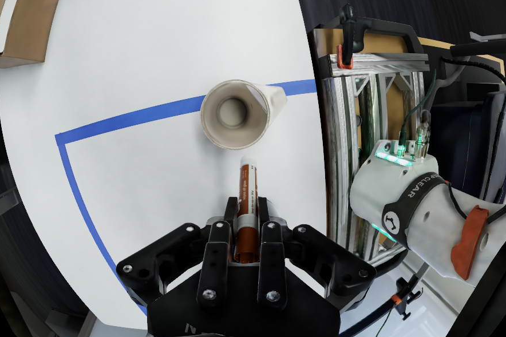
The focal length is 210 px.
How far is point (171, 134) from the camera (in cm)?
33.2
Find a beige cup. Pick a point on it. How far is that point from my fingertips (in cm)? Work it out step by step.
Where the fingertips would meet: at (247, 208), depth ≈ 17.0 cm
Beige cup: at (240, 108), depth ≈ 33.7 cm
Forward = object depth - fingertip depth = 33.7 - 17.0 = 16.7 cm
Right of the fingertips ≈ -1.6 cm
Down from the fingertips ≈ -11.0 cm
Total distance = sqrt(forward^2 + right^2 + down^2) = sqrt(16.7^2 + (-1.6)^2 + (-11.0)^2) = 20.1 cm
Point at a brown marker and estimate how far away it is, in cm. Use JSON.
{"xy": [246, 196], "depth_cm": 17.2}
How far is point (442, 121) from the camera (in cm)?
31.3
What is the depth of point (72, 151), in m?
0.307
